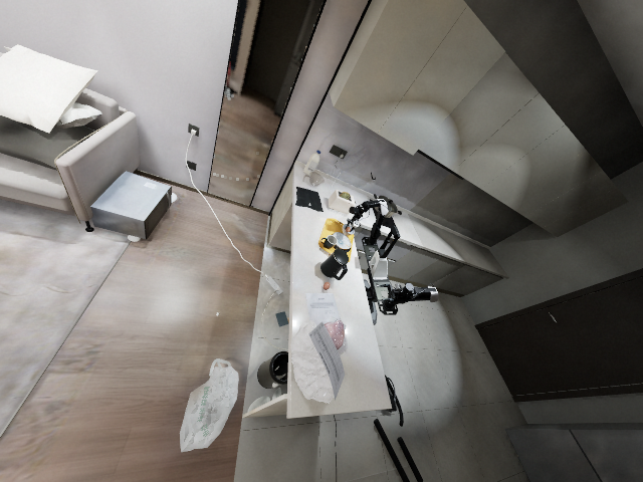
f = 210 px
<question>distance camera the paper sheet @ [334, 358]
I need it in m. Roughly is fine.</question>
<answer>around 1.1 meters</answer>
<question>If you measured from the camera, would the white printed paper @ [317, 306] or the toaster @ [335, 198] be closer?</question>
<answer>the white printed paper</answer>
<question>Give me the depth of the point at [253, 215]. I need it in m. Roughly is fine.</question>
<answer>around 2.6 meters</answer>
<question>Distance of the bagged pink meat @ [334, 329] from the lens? I need it in m. Roughly is fine.</question>
<answer>around 1.2 meters</answer>
<question>Can you estimate how far the white plastic bag @ [310, 376] is from the white printed paper @ [317, 306]? I need it in m. Roughly is fine.</question>
<answer>around 0.4 meters</answer>
<question>Estimate the true distance between the black cloth @ [305, 196] and the toaster @ [335, 198]. I need it in m. Roughly is fine.</question>
<answer>around 0.3 meters</answer>
<question>Say the depth of the black cloth @ [305, 196]. I need it in m. Roughly is fine.</question>
<answer>around 1.9 meters</answer>
